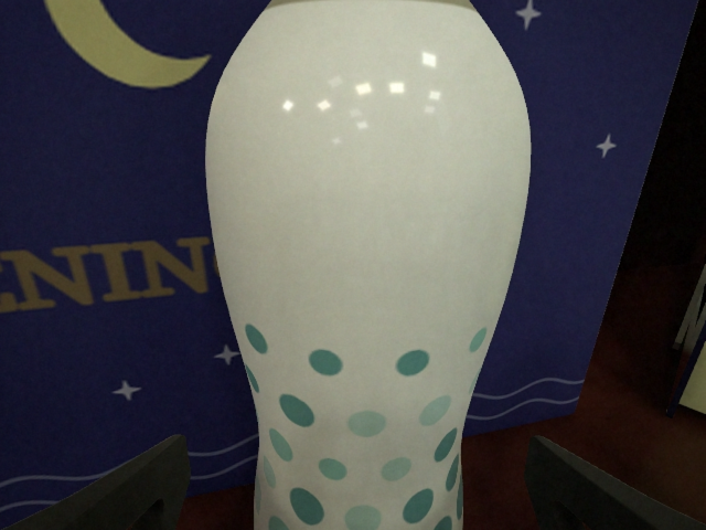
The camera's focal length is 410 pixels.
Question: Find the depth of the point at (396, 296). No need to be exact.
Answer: 7 centimeters

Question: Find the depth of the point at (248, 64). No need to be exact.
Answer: 7 centimeters

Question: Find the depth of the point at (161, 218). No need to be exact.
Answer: 12 centimeters

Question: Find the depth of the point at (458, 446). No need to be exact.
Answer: 11 centimeters

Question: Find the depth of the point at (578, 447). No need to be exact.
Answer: 20 centimeters

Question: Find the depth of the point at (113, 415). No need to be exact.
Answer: 14 centimeters

